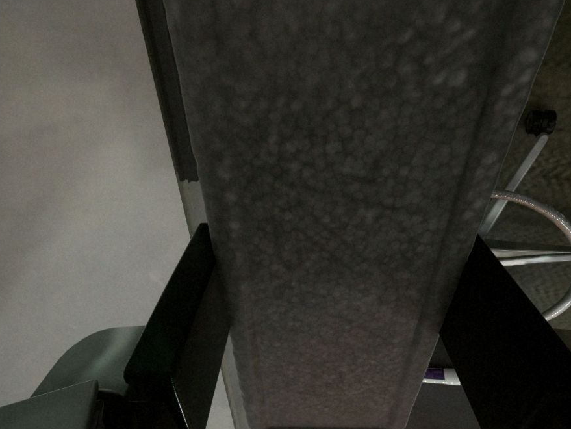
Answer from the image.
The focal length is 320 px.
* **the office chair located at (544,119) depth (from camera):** 0.775 metres.
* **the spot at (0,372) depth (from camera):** 0.125 metres.
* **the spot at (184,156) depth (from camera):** 0.184 metres.
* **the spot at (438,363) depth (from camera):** 0.405 metres.
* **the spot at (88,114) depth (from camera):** 0.134 metres.
